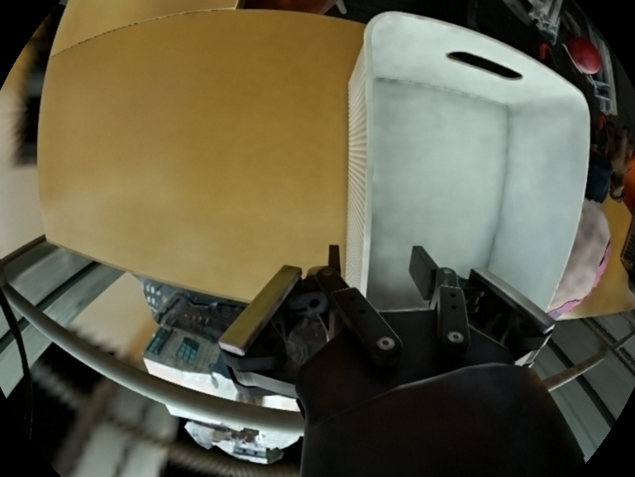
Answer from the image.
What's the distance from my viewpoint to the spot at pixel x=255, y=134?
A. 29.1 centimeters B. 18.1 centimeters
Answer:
A.
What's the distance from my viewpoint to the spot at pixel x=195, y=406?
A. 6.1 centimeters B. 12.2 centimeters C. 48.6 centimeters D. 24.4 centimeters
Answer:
D.
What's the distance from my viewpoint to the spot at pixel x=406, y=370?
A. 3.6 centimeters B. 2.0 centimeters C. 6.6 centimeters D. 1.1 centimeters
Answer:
C.
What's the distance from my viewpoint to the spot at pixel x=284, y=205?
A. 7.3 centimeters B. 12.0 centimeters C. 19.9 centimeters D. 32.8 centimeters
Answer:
D.
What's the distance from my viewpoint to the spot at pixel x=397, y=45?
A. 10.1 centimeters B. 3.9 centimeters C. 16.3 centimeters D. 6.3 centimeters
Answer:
C.
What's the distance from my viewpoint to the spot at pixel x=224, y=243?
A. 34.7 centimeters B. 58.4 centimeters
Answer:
A.
